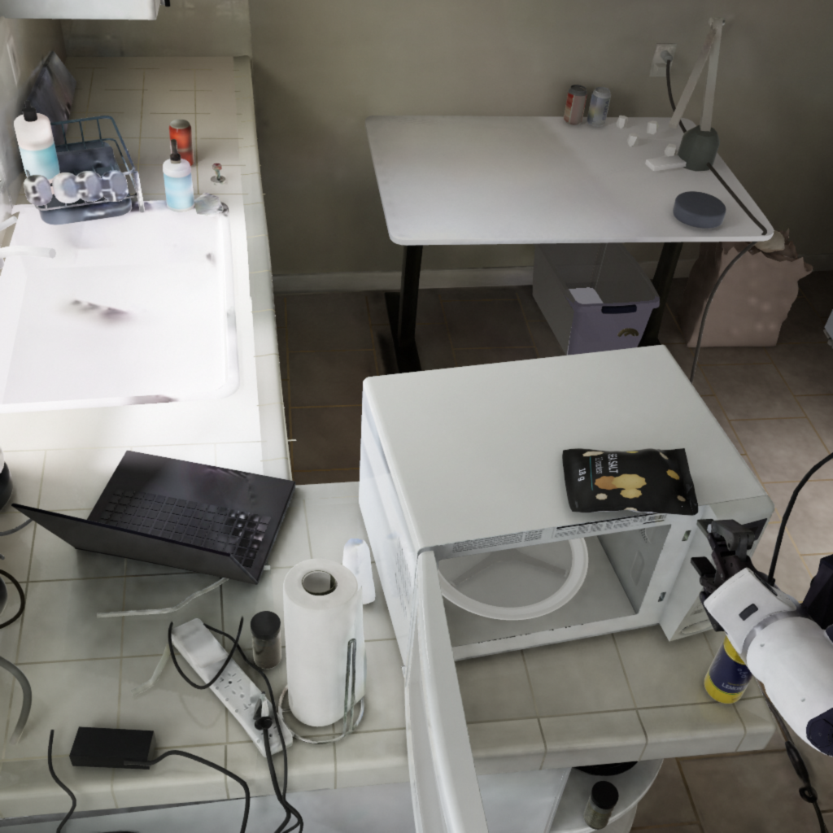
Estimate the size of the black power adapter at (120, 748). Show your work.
Physical size ≈ 11.0 cm
Edges: (72, 746), (153, 750)
Size in the image = sqrt((153 - 72)^2 + (750 - 746)^2) = 81 px
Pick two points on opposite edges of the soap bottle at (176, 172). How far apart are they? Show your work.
Physical size ≈ 17.9 cm
Edges: (173, 139), (181, 212)
Size in the image = sqrt((181 - 173)^2 + (212 - 139)^2) = 73 px
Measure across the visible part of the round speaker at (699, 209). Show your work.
Physical size ≈ 15.5 cm
Edges: (673, 204), (724, 214)
Size in the image = sqrt((724 - 673)^2 + (214 - 204)^2) = 52 px
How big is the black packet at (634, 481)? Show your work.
Physical size ≈ 18.0 cm
Edges: (564, 481), (692, 481)
Size in the image = 692 - 564 = 128 px
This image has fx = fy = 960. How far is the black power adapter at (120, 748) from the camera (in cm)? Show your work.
Distance = focal length * physical size / size in the image = 960 * 11.0 / 81 = 130.4 cm
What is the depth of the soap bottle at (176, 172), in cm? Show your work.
Distance = focal length * physical size / size in the image = 960 * 17.9 / 73 = 235.4 cm
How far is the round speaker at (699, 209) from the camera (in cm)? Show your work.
Distance = focal length * physical size / size in the image = 960 * 15.5 / 52 = 286.2 cm
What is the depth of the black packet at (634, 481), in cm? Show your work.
Distance = focal length * physical size / size in the image = 960 * 18.0 / 128 = 135.0 cm
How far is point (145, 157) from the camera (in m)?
2.601
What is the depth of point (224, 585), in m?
1.584
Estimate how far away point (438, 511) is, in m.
1.321
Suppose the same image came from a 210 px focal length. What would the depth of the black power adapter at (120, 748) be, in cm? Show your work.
Distance = focal length * physical size / size in the image = 210 * 11.0 / 81 = 28.5 cm
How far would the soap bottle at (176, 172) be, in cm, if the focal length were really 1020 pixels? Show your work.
Distance = focal length * physical size / size in the image = 1020 * 17.9 / 73 = 250.1 cm
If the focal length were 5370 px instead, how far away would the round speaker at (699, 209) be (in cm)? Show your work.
Distance = focal length * physical size / size in the image = 5370 * 15.5 / 52 = 1600.7 cm
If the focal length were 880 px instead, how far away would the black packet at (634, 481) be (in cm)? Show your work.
Distance = focal length * physical size / size in the image = 880 * 18.0 / 128 = 123.8 cm
